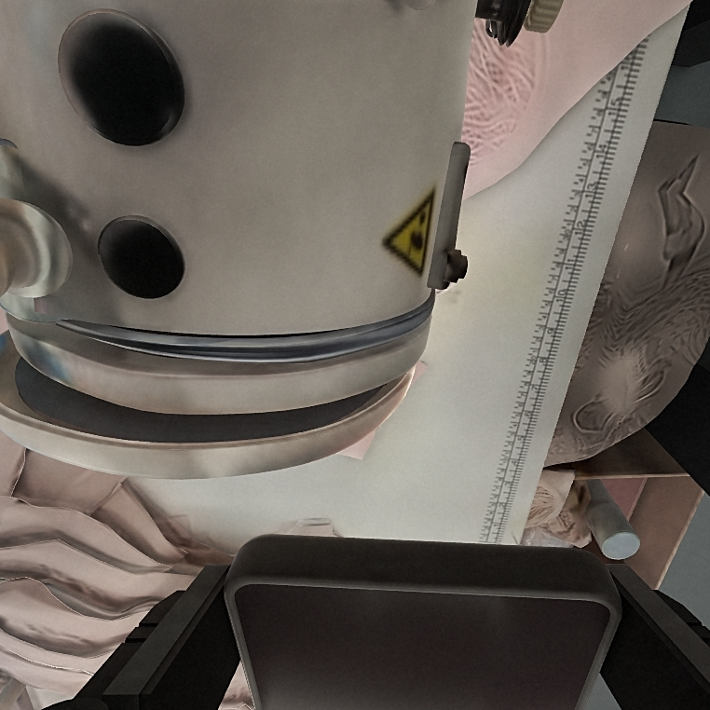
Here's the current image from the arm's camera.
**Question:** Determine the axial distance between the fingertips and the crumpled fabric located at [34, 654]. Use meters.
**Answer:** 0.228

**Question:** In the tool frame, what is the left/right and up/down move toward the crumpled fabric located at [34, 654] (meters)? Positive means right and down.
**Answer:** (-0.283, 0.188)

